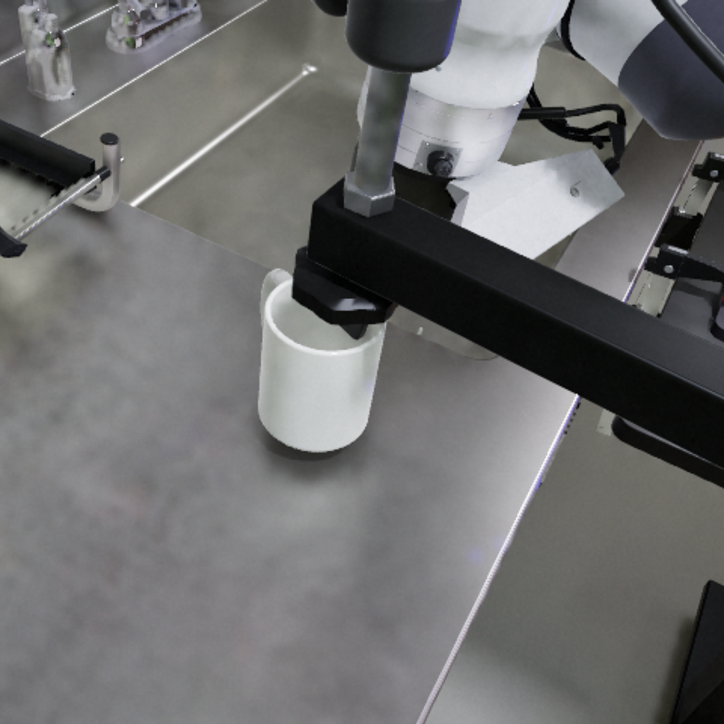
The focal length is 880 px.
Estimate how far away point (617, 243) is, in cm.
90.2
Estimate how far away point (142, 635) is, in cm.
55.0
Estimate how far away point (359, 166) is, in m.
0.242
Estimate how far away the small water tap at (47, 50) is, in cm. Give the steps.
Physical size ≈ 4.8 cm
Opposite edges: (25, 54), (69, 47)
Apparent size = √((69 − 25)² + (54 − 47)²) = 45 px
Depth = focal length × physical size / apparent size = 880 × 4.8 / 45 = 93.9 cm
